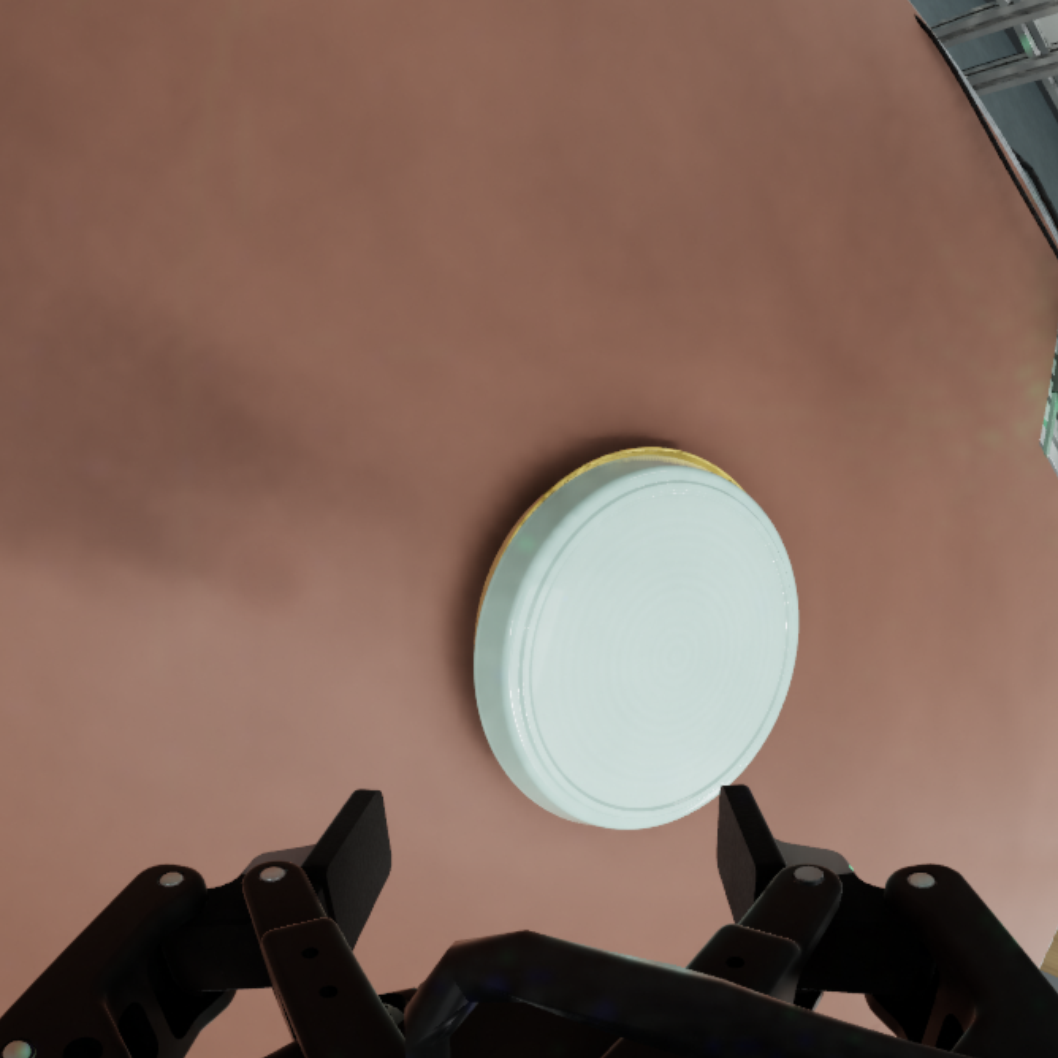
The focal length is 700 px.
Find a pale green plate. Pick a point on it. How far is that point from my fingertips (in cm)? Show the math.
Where the fingertips would meet: at (552, 811), depth ≈ 15.9 cm
Pale green plate: at (669, 645), depth ≈ 31.4 cm
Ahead = object depth - fingertip depth = 31.4 - 15.9 = 15.5 cm
Right of the fingertips ≈ 4.0 cm
Down from the fingertips ≈ -2.4 cm
Distance = √(ahead² + right² + down²) = √(15.5² + 4.0² + (-2.4)²) = 16.2 cm
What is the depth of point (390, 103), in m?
0.247
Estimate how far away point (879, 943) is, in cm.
9.6
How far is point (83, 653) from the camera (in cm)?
21.0
